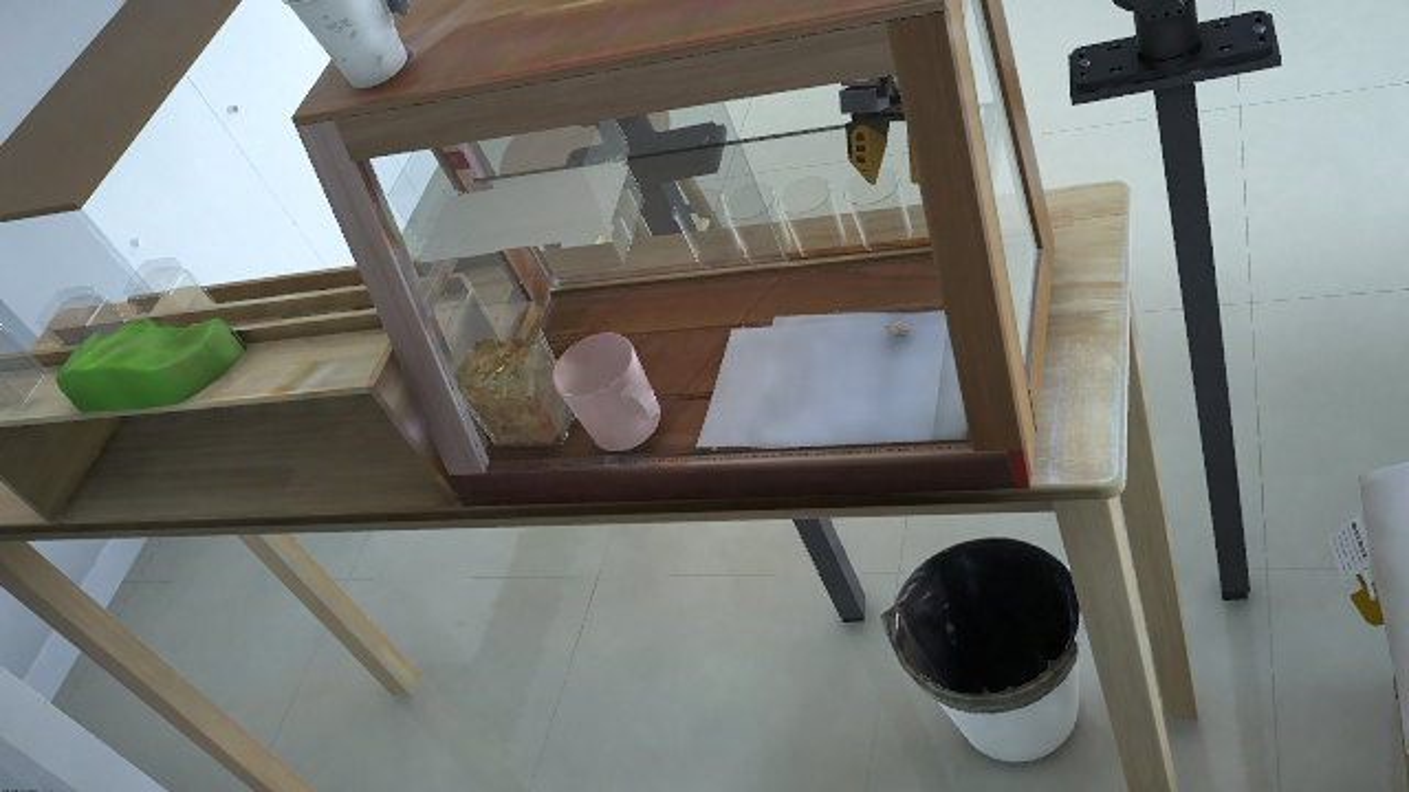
Of the clear container at x=183, y=291 and the wooden rack, the one with the larger depth is the clear container.
In real life, the green cloth is about 0.19 m long.
For the green cloth, the width is 0.09 m.
As the crow flies, the wooden rack at x=278, y=328 to the green cloth at x=155, y=375 is 0.12 m.
Measured from the camera, the closer of the bin at x=985, y=632 and the green cloth is the green cloth.
Measured in 3D, the distance from the clear container at x=183, y=291 to the bin at x=985, y=632 is 1.29 m.
